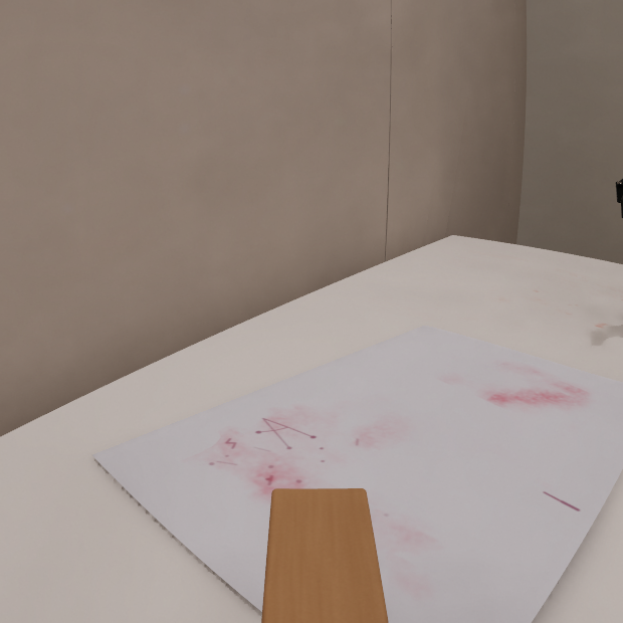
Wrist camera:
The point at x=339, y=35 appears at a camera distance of 0.535 m.
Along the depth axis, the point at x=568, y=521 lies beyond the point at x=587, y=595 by 0.036 m.
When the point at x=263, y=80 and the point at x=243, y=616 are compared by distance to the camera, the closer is the point at x=243, y=616.
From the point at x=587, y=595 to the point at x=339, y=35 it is 0.573 m.
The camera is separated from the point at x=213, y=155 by 0.397 m.
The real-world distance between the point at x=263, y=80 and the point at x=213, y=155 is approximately 0.098 m.
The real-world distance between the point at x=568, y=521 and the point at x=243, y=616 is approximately 0.136 m.
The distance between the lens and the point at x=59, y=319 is 0.294 m.
